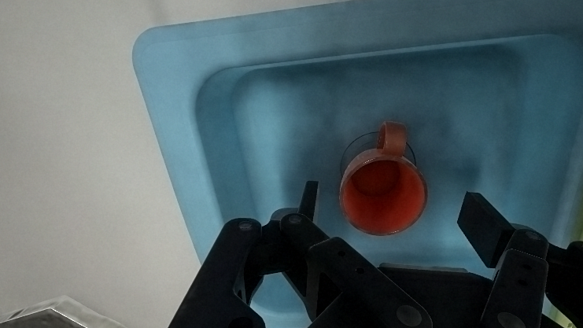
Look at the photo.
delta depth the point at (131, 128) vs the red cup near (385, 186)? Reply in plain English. The gap is 2.5 in.
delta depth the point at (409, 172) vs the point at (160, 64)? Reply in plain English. The gap is 1.6 in.
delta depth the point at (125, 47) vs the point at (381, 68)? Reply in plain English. The gap is 2.7 in.
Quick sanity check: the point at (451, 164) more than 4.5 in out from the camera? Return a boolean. True
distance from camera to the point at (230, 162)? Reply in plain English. Roughly 7.8 in.
